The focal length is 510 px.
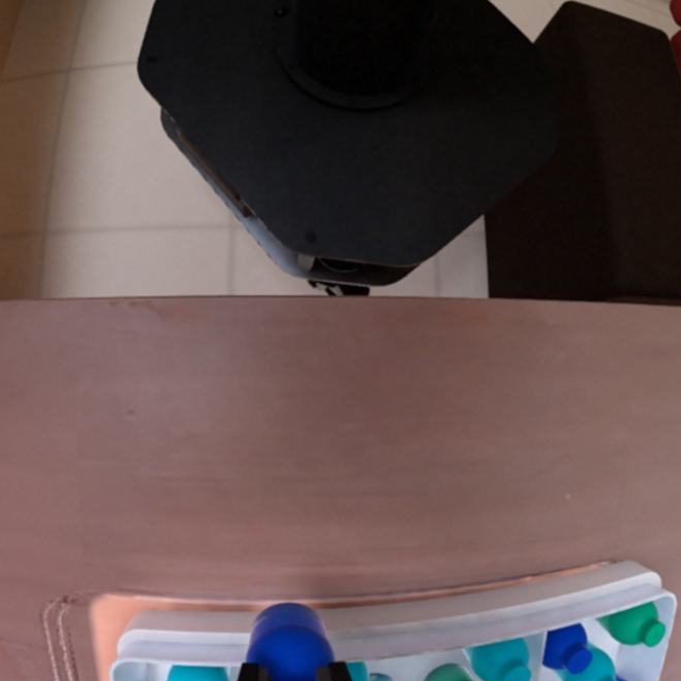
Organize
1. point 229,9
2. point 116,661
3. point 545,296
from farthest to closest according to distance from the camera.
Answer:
point 545,296
point 229,9
point 116,661

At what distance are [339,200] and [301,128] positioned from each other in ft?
0.324

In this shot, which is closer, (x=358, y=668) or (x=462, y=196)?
(x=358, y=668)

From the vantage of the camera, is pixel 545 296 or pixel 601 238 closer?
pixel 601 238

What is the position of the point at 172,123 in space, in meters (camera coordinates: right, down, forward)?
(-0.241, -0.322, 0.672)

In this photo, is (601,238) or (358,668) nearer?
(358,668)

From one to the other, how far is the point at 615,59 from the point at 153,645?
2.680 ft

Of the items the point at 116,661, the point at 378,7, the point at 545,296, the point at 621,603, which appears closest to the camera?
the point at 116,661

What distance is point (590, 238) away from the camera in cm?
61.3

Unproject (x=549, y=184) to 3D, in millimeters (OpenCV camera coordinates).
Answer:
(326, -237, 713)

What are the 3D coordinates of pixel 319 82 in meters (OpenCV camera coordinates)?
(-0.018, -0.301, 0.541)

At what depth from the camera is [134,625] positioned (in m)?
0.174

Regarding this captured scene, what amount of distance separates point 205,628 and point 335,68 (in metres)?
0.525

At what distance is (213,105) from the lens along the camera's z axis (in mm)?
539

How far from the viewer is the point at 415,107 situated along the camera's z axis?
56.7cm

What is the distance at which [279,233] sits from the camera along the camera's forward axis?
0.539 meters

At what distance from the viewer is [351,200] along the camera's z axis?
0.551m

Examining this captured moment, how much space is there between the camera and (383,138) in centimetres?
56.0

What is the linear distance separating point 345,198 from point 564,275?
35.4cm

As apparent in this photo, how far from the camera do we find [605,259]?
583 millimetres

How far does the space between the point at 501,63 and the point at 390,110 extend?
0.186 meters

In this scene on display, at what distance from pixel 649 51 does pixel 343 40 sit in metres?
0.515

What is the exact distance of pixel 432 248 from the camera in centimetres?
55.8
